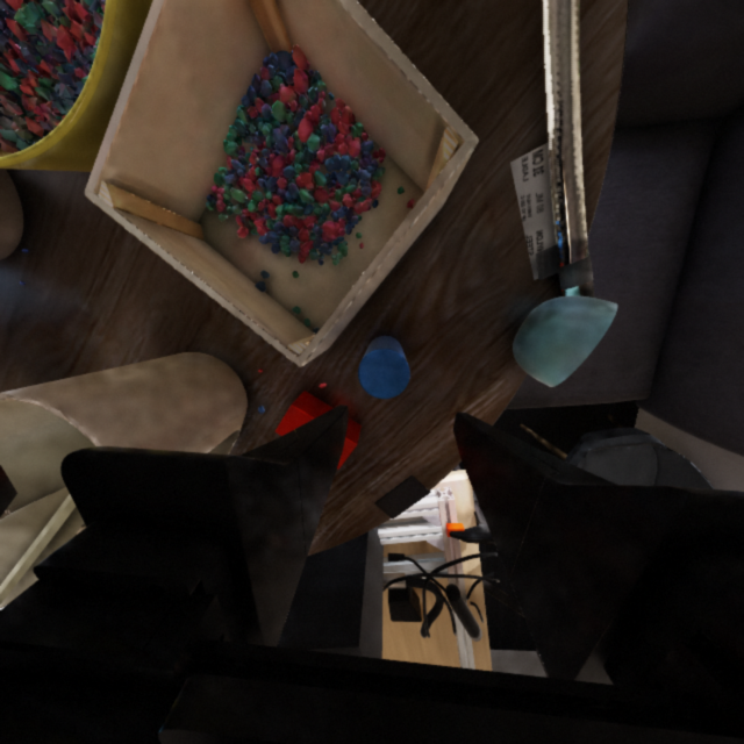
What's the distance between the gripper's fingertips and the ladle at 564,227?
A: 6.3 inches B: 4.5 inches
A
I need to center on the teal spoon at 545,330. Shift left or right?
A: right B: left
A
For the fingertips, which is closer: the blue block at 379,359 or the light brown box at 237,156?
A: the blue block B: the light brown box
A
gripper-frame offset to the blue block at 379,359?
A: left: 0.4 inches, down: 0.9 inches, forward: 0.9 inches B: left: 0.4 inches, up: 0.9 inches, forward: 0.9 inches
B
